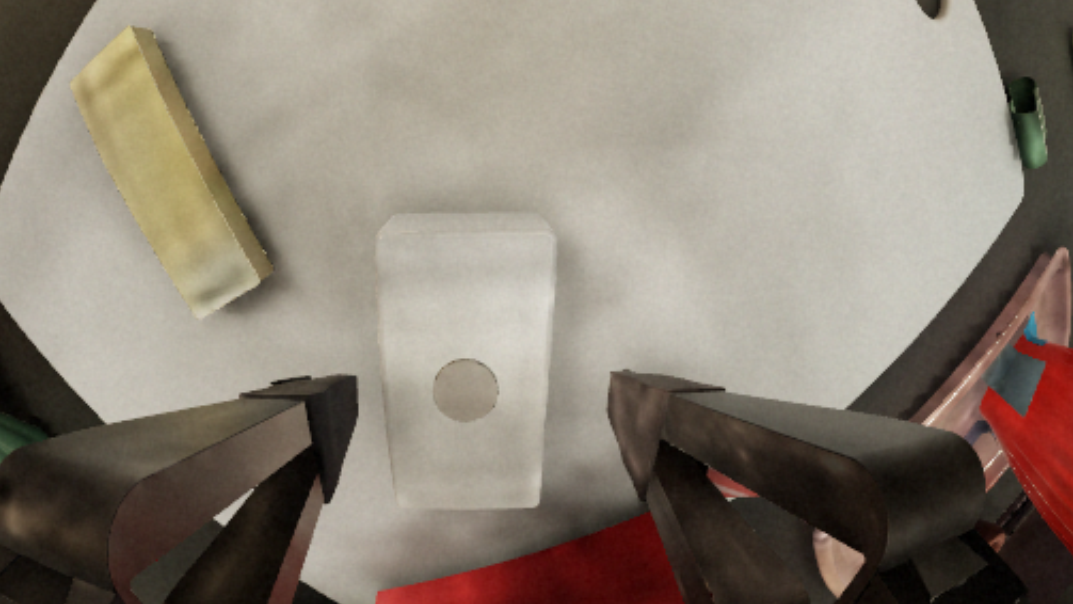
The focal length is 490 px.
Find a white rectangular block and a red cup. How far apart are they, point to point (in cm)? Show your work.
White rectangular block: pixel (493, 400), depth ~ 11.0 cm
Red cup: pixel (1005, 391), depth ~ 13.2 cm
Difference across the image ~ 26.5 cm
Depth difference = 13.2 - 11.0 = 2.2 cm
Total distance = sqrt(difference across the image**2 + depth difference**2) = sqrt(26.5**2 + 2.2**2) = 26.6 cm
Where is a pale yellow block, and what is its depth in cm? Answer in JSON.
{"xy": [212, 267], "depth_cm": 11.2}
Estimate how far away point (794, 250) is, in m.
0.12
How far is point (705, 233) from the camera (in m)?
0.12
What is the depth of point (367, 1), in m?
0.10
